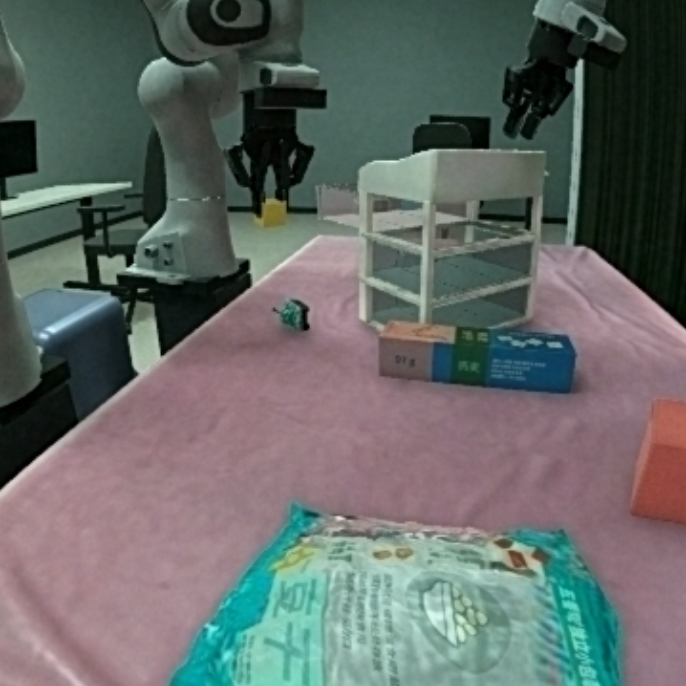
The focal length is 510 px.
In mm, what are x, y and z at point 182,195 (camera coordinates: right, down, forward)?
(-280, -246, 824)

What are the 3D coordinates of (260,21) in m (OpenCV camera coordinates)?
(-0.109, -0.389, 0.535)

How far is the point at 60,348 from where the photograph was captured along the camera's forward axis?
66.1cm

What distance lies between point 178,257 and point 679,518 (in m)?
0.82

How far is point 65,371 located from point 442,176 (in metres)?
0.49

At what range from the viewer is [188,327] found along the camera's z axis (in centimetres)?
90.4

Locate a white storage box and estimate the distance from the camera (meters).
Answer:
(448, 274), 0.597 meters

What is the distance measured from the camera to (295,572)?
0.908 feet

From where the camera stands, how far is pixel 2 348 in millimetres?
450

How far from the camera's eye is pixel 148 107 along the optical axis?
0.72 m

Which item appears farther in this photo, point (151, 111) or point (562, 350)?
point (151, 111)

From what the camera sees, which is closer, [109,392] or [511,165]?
[511,165]

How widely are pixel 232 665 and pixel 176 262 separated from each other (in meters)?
0.74

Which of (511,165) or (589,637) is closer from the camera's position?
(589,637)

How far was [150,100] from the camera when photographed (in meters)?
0.70

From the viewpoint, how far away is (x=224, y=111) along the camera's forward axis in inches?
33.36

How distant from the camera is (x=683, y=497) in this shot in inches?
11.92

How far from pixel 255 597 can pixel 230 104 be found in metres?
0.83
